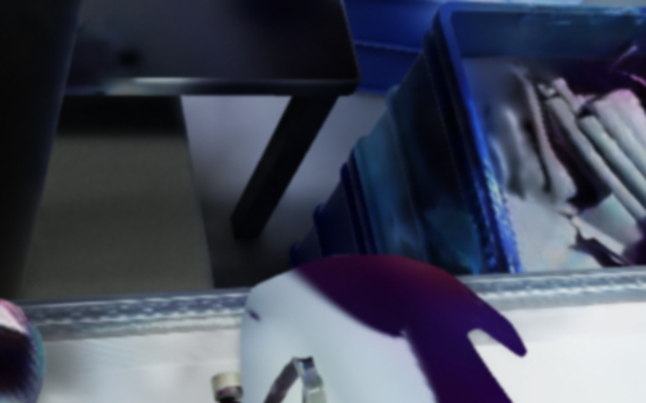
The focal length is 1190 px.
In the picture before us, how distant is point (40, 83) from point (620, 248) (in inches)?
25.18

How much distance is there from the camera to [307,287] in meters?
0.868

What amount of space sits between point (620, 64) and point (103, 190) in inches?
24.03

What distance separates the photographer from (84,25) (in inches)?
51.92

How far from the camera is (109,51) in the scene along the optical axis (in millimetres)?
1312

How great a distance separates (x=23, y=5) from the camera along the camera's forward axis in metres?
0.817

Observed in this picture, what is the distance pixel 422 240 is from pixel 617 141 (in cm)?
23.8

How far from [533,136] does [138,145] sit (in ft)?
1.534

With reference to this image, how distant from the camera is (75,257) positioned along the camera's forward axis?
133.5 cm

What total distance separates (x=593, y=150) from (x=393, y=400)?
1.852ft

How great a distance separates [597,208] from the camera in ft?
4.246

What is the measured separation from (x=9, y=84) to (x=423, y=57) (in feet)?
1.785

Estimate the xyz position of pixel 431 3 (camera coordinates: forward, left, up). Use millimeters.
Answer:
(1738, -153, 280)

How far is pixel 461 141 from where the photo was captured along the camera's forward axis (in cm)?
123.1

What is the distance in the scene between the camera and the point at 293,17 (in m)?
1.418

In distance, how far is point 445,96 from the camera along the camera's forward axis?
126.5 cm

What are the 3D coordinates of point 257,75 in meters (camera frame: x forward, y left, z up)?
(1.359, 0.075, 0.141)

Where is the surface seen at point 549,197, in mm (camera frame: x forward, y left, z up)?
(1281, -239, 3)
